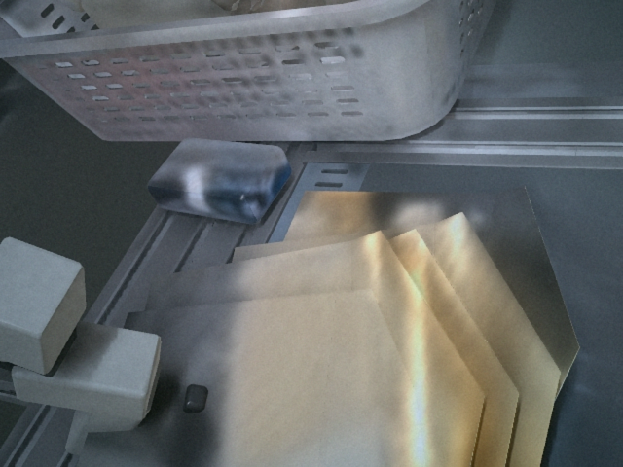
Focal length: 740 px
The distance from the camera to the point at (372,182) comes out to 16.6 in.
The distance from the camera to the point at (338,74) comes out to 19.6 in.
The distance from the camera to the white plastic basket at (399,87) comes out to 15.5 in.
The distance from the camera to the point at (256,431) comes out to 12.0 in.
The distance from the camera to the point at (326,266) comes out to 14.3 in.
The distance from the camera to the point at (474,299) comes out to 12.7 in.
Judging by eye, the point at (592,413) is 11.6 in from the camera.
